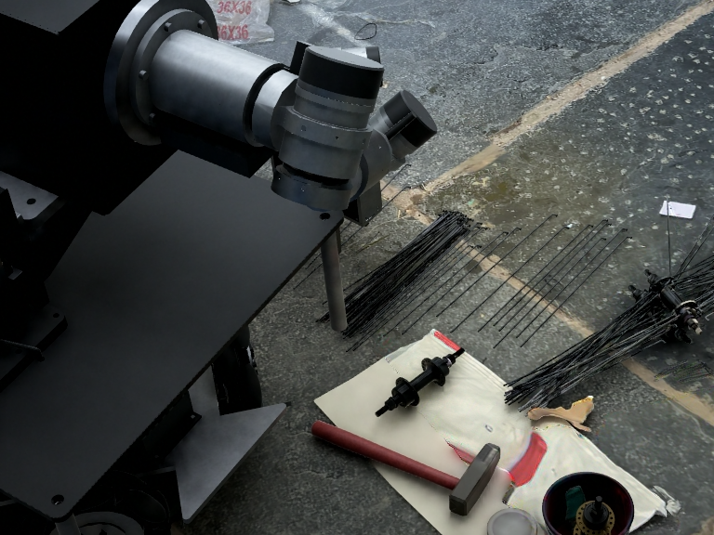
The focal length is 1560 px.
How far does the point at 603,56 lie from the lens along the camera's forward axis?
2493 millimetres

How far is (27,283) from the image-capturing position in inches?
63.85

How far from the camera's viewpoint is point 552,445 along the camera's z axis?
1923 millimetres

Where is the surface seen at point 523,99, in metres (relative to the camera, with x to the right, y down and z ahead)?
(0.260, -0.261, 2.431)

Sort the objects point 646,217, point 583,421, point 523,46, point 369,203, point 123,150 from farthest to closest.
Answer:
point 523,46, point 646,217, point 369,203, point 583,421, point 123,150

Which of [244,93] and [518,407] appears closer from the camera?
[244,93]

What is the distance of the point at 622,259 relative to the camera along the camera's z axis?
2167mm

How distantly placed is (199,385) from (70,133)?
44.9 centimetres

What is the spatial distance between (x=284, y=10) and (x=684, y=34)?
669 millimetres

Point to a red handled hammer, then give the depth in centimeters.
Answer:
(483, 474), 188.5 centimeters

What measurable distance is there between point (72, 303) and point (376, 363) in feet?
1.605

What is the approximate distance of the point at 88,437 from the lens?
1579mm

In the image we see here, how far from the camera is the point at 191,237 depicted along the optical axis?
1.777m

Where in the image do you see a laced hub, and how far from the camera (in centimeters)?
(666, 295), 201.8 centimeters

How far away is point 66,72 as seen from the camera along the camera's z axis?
145.1 centimetres

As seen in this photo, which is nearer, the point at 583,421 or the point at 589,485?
the point at 589,485

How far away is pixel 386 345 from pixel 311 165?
71.6 cm

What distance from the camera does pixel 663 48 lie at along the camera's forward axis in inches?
98.19

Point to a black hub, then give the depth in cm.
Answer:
(401, 395), 197.7 cm

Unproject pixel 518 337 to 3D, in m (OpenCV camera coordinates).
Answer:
(0.215, 0.094, 2.079)
